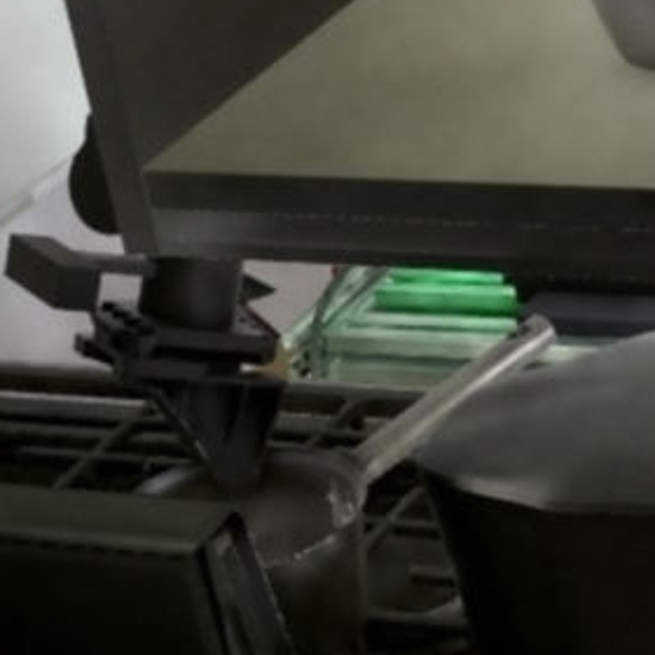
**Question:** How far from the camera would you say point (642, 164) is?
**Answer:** 132 centimeters

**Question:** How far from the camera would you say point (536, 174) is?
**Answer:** 133 centimeters

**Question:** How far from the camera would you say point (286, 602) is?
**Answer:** 196 centimeters

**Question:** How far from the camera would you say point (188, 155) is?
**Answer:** 142 centimeters

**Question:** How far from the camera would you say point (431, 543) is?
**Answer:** 218 centimeters

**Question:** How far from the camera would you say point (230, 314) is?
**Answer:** 205 centimeters

